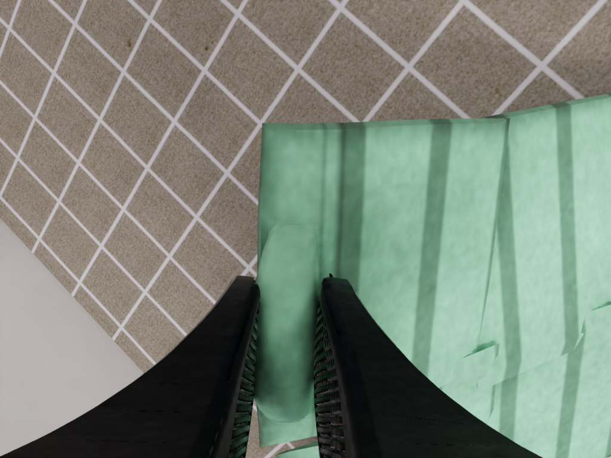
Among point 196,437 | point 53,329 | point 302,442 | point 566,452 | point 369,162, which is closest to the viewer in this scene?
point 196,437

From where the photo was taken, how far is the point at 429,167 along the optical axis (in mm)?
147

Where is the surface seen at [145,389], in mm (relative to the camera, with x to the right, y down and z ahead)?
(-21, 21, 74)

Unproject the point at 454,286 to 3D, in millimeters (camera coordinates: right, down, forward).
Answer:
(43, 17, 163)

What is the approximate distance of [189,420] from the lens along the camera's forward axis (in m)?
0.067

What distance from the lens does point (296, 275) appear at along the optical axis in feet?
0.359

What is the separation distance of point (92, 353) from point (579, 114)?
36.2 centimetres

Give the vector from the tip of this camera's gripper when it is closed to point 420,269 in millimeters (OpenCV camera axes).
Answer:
(35, -7, 32)

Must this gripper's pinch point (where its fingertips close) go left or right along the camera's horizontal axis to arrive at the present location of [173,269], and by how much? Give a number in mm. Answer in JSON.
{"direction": "left", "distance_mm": 86}

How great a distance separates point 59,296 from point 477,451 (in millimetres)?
424

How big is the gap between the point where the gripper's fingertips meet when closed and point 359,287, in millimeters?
24

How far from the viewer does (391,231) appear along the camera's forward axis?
0.144 metres

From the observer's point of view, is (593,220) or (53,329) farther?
(53,329)

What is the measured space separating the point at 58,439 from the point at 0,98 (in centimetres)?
41.9

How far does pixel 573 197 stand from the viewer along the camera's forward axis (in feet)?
0.592

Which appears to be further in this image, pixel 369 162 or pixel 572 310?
pixel 572 310

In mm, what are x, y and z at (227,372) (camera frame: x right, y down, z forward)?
(-11, 20, 80)

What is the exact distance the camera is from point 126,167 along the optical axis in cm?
37.7

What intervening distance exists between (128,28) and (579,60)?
0.837 feet

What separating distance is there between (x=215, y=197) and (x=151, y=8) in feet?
0.389

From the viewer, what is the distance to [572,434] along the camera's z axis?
0.217 m

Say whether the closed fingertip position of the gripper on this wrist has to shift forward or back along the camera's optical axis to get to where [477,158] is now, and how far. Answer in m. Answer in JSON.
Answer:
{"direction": "forward", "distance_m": 0.032}

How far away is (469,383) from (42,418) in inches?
11.56

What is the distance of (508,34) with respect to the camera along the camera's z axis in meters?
0.258

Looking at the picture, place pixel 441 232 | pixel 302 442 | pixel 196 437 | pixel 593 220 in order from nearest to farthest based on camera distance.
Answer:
pixel 196 437, pixel 441 232, pixel 593 220, pixel 302 442

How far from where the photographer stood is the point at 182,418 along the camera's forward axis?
6.7cm
